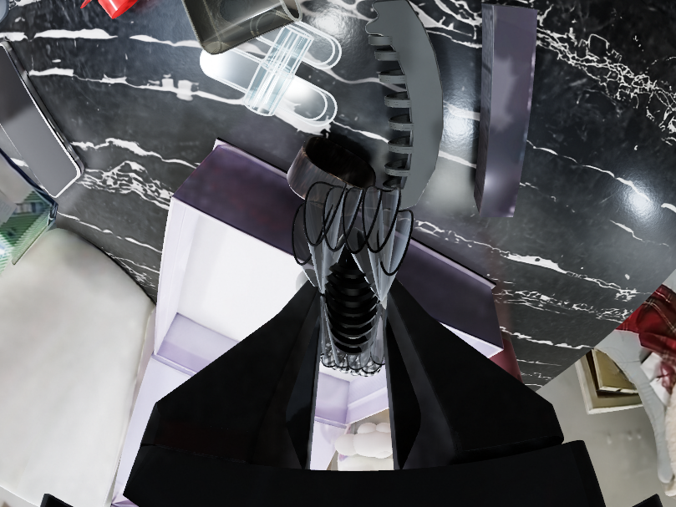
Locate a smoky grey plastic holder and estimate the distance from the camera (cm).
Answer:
(245, 14), 11.8 cm

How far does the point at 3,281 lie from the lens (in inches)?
8.01

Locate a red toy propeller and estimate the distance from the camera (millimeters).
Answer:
(113,4), 115 millimeters

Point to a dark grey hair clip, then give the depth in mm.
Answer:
[402, 28], 125 mm

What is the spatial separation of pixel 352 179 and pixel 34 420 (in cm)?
30.3

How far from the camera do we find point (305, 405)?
0.094m

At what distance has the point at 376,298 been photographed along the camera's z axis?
105 mm

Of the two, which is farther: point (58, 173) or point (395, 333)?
point (58, 173)

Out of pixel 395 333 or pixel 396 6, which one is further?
pixel 396 6

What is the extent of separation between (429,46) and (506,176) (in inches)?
3.04

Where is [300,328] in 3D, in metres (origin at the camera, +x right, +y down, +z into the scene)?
(-0.009, 0.017, 0.075)

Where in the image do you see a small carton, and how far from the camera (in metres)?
(7, 202), 0.212 metres

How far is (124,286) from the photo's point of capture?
296mm

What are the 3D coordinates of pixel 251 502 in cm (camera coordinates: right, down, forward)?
(-1.2, 3.3, 3.6)

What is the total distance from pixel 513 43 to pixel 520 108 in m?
0.031

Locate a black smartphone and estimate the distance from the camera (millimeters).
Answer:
(42,150), 202 millimeters

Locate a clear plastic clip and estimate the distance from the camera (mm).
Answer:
(290, 45), 134 mm

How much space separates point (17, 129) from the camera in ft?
0.617

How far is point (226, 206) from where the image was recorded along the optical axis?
16.7 centimetres

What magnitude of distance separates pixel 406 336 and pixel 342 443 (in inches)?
12.19

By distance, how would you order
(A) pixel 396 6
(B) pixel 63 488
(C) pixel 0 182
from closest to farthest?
(A) pixel 396 6 < (B) pixel 63 488 < (C) pixel 0 182

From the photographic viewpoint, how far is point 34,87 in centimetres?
16.9

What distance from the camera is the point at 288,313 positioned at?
8.3cm
